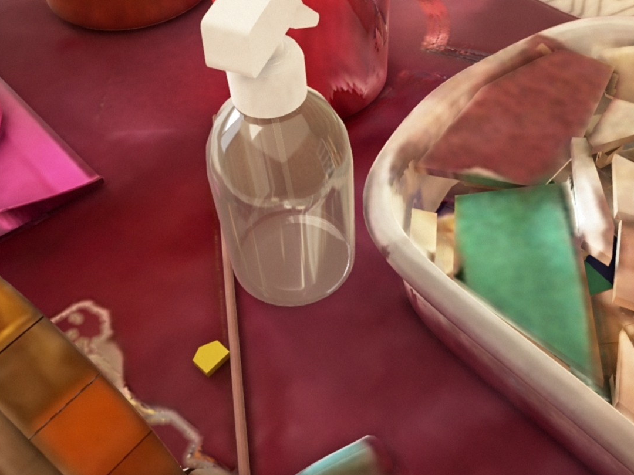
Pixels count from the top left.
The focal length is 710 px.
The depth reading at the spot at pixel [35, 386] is 19 centimeters.
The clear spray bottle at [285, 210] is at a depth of 26 centimeters.
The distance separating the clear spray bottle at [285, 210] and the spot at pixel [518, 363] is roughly 10 centimeters.
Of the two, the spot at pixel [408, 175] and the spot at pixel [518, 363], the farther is the spot at pixel [408, 175].
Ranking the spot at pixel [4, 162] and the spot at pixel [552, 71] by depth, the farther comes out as the spot at pixel [4, 162].
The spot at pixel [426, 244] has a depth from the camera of 28 centimeters.
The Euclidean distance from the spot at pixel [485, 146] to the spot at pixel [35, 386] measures 20 centimeters.
